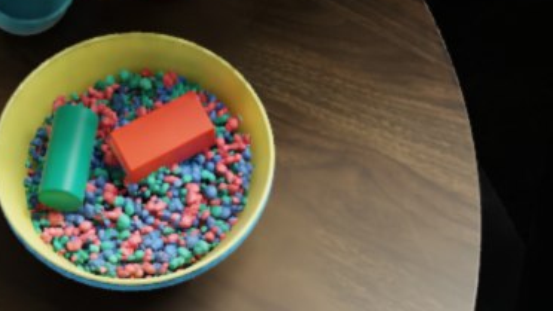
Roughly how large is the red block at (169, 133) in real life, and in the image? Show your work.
True span ≈ 6.2 cm
Opposite edges: (119, 160), (207, 114)
Span in pixels = √((207 − 119)² + (160 − 114)²) = 99 px
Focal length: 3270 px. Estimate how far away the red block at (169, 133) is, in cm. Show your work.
Distance = focal length × true span ÷ span in pixels = 3270 × 6.2 ÷ 99 = 204.8 cm
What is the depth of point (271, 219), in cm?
208.4
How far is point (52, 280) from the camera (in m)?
2.076
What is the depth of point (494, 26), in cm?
332.1
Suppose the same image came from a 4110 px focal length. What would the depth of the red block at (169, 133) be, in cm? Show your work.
Distance = focal length × true span ÷ span in pixels = 4110 × 6.2 ÷ 99 = 257.4 cm
